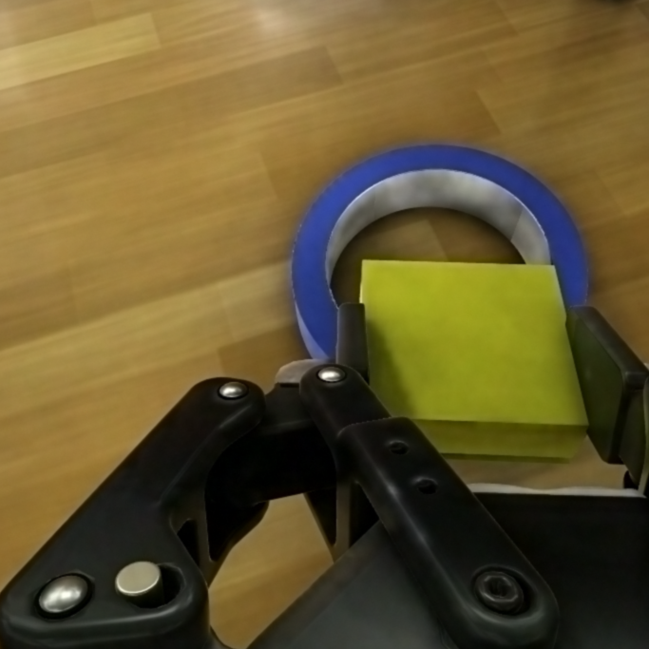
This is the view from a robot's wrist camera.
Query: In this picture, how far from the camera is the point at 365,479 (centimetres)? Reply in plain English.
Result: Measured from the camera, the point at 365,479 is 9.2 centimetres away.
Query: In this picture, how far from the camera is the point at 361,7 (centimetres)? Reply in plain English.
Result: Measured from the camera, the point at 361,7 is 31.5 centimetres away.
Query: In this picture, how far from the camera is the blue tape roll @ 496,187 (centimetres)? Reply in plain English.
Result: Measured from the camera, the blue tape roll @ 496,187 is 23.7 centimetres away.
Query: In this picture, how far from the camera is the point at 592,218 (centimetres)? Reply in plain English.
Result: Measured from the camera, the point at 592,218 is 25.6 centimetres away.
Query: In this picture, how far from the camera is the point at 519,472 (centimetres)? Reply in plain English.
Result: Measured from the camera, the point at 519,472 is 21.4 centimetres away.
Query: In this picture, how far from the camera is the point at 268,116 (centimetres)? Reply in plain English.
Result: Measured from the camera, the point at 268,116 is 28.6 centimetres away.
